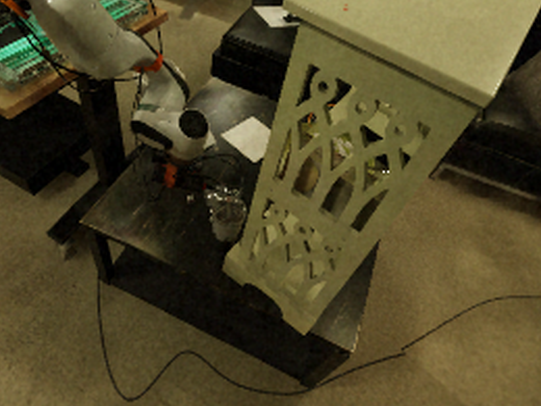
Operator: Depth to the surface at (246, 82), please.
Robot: approx. 1.87 meters
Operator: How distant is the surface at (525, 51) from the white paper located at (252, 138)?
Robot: approx. 1.49 meters
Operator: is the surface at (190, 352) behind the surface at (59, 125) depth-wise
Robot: no
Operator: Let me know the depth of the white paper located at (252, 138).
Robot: approx. 1.34 meters
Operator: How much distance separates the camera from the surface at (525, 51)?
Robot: approx. 1.87 meters
